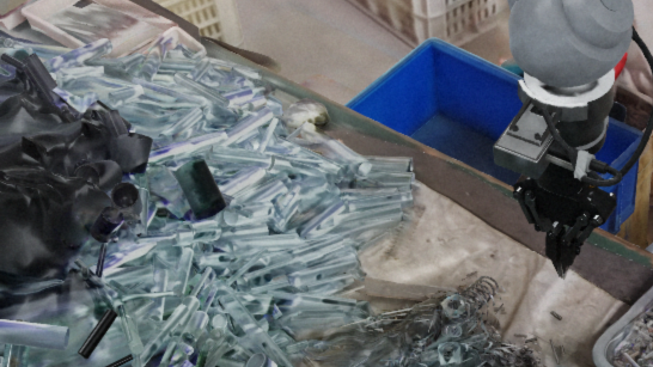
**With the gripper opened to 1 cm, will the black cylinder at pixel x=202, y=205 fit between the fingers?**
No.

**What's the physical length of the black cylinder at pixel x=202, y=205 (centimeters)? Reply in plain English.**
It's 6.1 cm long.

